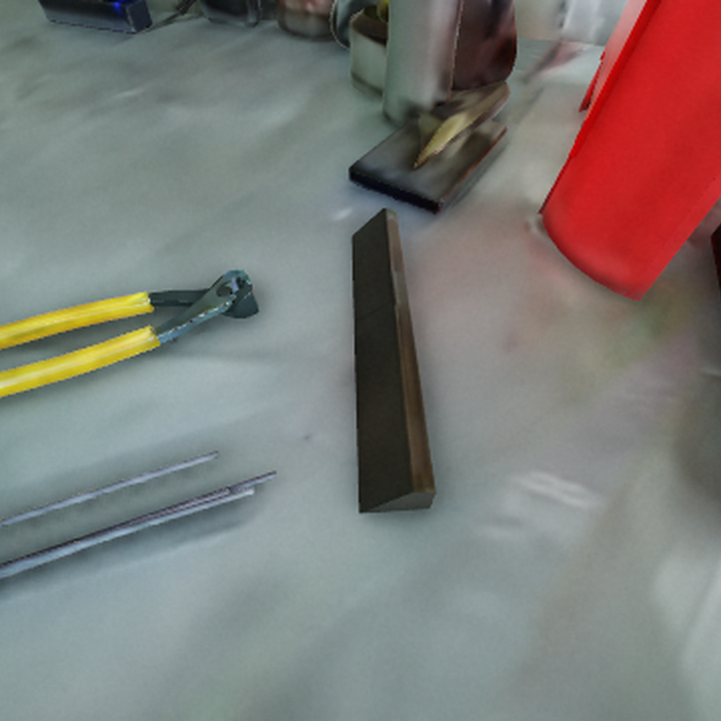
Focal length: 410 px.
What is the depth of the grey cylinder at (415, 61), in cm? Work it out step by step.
Real span ≈ 6.9 cm
Edge pixels: (386, 60), (454, 64)
Span in pixels = √((454 − 386)² + (64 − 60)²) = 68 px
Distance from the camera = focal length × real span ÷ span in pixels = 410 × 6.9 ÷ 68 = 41.6 cm
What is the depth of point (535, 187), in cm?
40.1
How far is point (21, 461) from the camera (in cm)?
20.5
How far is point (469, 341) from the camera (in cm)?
27.5
